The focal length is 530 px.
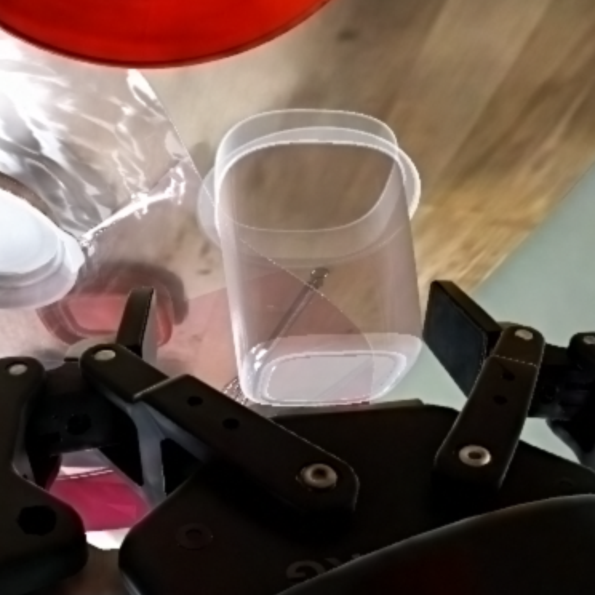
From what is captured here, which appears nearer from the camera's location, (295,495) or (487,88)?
(295,495)

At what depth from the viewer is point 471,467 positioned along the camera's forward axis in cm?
7.8

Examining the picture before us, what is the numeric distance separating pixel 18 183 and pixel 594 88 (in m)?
0.212

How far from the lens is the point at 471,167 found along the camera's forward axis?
0.194 metres

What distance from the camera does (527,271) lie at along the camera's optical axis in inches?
10.01

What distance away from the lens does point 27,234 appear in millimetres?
193

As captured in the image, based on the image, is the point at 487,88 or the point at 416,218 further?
the point at 416,218

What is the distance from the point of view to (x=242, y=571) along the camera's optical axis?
64 mm

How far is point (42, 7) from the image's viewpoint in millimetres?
74

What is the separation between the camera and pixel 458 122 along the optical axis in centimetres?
17.3

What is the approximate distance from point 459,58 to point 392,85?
0.077 ft

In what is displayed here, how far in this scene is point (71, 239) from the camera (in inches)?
7.02

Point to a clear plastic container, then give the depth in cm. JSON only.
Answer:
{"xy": [346, 309], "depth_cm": 13.4}

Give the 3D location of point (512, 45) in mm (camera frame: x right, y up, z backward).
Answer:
(71, 76, -145)

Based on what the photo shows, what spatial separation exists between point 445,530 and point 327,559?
2.8 cm

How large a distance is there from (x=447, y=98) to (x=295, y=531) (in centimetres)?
14.3

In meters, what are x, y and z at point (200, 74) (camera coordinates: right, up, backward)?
(-0.028, 0.066, -0.145)

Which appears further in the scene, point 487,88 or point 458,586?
point 487,88
